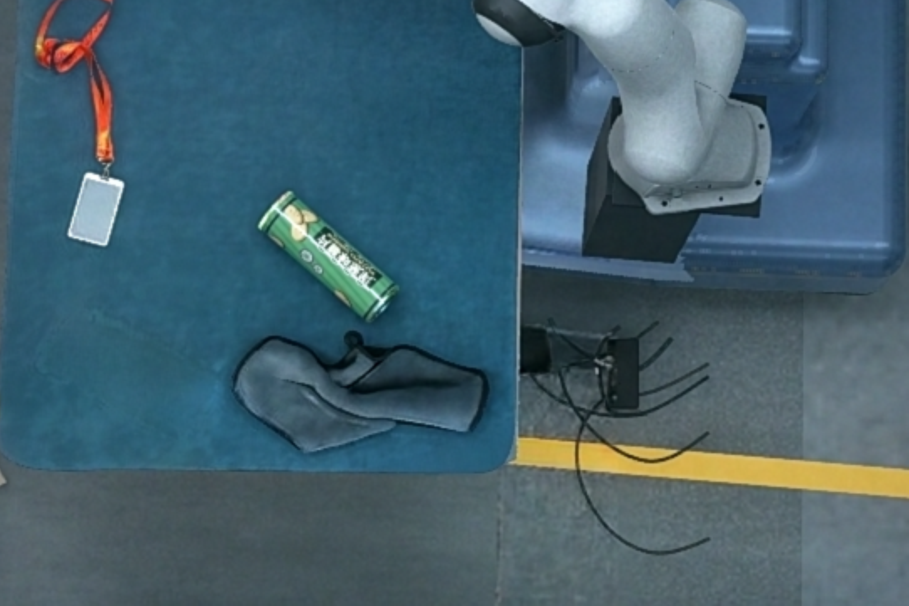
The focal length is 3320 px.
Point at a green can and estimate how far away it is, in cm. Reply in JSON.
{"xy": [349, 284], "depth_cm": 447.6}
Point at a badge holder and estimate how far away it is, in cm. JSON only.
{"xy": [91, 212], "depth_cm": 455.1}
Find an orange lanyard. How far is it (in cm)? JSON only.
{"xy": [104, 114], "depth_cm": 457.7}
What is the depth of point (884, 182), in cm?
503.4
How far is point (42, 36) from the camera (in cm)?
460.4
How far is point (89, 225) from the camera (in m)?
4.547
